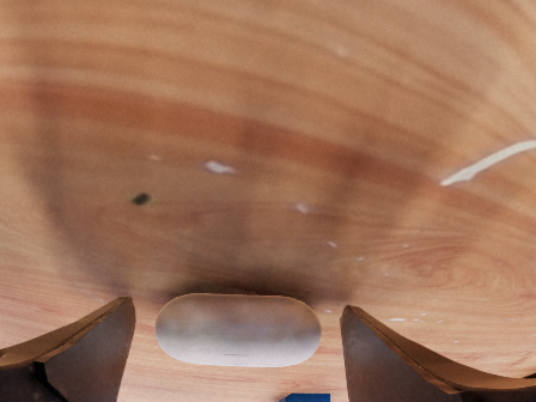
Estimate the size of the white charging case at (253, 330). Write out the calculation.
Actual size ≈ 6.5 cm
Opposite edges: (154, 327), (321, 333)
Apparent size = √((321 − 154)² + (333 − 327)²) = 167 px
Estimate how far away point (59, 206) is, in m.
0.105
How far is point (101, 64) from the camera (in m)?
0.065
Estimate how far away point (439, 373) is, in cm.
7.5
